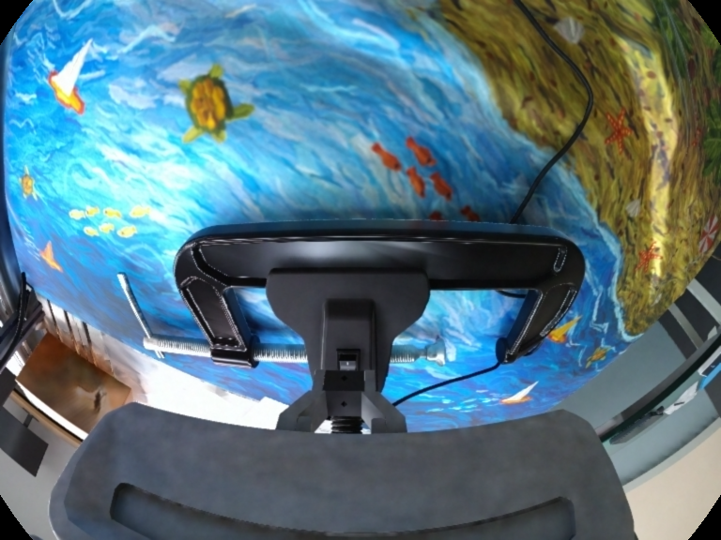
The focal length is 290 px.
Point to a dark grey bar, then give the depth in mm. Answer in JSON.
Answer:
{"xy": [635, 429], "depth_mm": 563}

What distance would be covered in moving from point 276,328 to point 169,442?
0.546 ft

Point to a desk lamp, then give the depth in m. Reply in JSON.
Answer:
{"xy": [326, 298], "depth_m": 0.165}

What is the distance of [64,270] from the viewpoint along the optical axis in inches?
8.12

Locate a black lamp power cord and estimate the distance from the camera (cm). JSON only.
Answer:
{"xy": [519, 211], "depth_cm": 17.1}

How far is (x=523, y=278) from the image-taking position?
6.85 inches

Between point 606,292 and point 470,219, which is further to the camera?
point 606,292

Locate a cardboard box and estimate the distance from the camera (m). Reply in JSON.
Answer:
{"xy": [50, 368], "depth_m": 0.249}

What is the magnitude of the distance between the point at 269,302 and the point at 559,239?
179 mm

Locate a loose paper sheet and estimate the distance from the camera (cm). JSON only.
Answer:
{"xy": [156, 377], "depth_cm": 30.7}

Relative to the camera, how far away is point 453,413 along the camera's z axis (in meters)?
0.34

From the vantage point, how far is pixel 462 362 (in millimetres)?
271

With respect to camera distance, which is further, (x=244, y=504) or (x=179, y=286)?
(x=179, y=286)

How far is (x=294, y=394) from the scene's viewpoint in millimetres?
306

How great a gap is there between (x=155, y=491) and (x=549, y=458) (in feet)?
0.42

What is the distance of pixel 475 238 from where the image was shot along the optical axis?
15.0cm

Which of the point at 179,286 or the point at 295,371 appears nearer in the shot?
the point at 179,286

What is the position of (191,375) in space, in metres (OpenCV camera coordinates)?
(-0.202, 0.126, 0.295)

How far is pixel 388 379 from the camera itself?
285mm

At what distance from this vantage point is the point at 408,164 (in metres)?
0.16

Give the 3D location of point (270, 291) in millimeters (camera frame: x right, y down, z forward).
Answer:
(-52, 12, 164)

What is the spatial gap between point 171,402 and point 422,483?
1.416 ft
